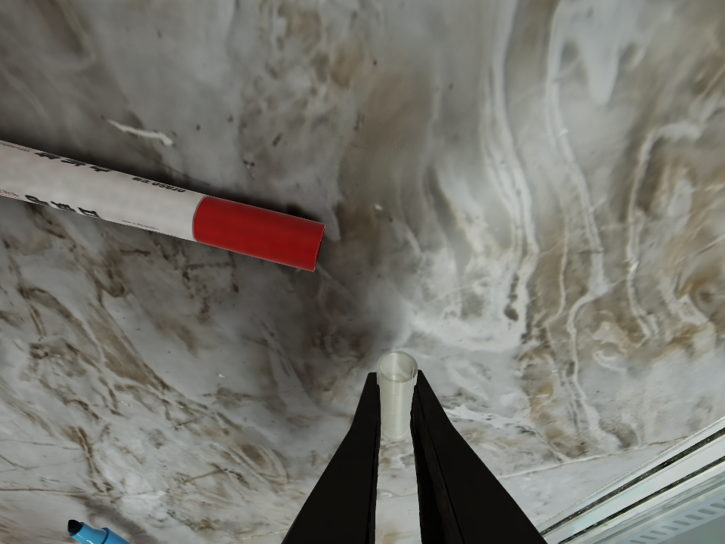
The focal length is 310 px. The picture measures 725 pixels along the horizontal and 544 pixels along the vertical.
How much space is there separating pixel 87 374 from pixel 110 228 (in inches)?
3.51

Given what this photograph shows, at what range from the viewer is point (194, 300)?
0.13 meters

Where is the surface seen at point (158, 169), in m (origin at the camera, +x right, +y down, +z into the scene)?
(-0.066, -0.033, 0.106)

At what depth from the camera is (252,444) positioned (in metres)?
0.19

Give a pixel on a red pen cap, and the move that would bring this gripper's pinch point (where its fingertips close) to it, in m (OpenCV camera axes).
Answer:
(226, 220), offset (-0.055, -0.062, -0.032)

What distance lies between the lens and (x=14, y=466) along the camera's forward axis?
0.21m

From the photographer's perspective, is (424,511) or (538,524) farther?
(538,524)

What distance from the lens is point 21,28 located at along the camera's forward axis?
0.09m

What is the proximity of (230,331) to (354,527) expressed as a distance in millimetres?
99

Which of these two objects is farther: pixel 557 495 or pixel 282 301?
pixel 557 495

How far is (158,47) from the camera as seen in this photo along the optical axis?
0.09m

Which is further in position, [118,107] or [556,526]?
[556,526]

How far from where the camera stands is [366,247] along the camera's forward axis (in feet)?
0.39

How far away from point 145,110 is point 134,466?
0.712 ft

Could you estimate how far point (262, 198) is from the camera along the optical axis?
10.9 cm

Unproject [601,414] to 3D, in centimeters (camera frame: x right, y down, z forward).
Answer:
(13.4, 7.9, 16.8)

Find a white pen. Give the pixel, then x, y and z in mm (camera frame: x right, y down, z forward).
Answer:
(175, 219), at (-55, -16, 97)

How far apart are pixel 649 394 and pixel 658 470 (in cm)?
9.6

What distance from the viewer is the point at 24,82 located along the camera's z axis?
0.09m
